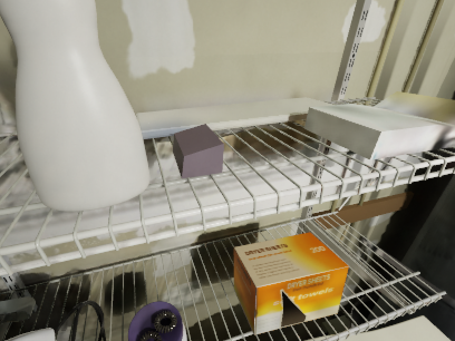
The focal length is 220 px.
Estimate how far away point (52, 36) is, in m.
0.14
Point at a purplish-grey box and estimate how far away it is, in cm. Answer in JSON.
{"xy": [192, 156], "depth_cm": 22.3}
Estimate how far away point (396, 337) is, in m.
0.62
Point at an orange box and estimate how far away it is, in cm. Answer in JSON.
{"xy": [264, 291], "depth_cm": 38.1}
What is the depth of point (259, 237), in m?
0.75
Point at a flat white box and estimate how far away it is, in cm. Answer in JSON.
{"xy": [391, 128], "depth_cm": 25.1}
